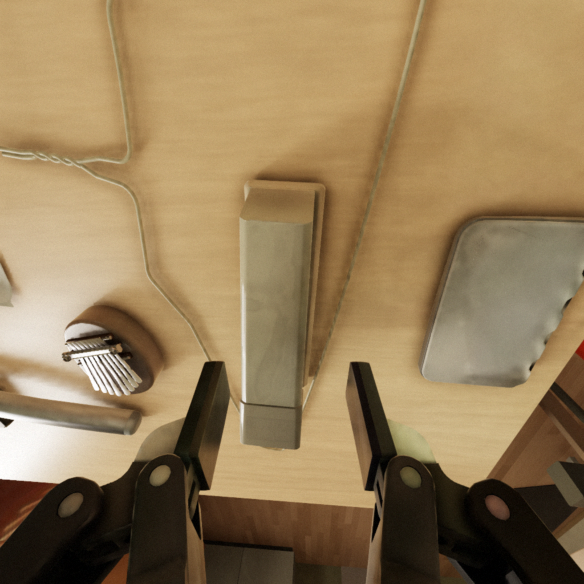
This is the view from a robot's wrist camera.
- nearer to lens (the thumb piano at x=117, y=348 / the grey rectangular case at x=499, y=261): the grey rectangular case
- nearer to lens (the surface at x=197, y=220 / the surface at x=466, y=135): the surface at x=466, y=135
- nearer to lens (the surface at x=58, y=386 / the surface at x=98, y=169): the surface at x=98, y=169
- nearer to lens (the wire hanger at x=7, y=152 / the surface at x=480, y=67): the surface at x=480, y=67
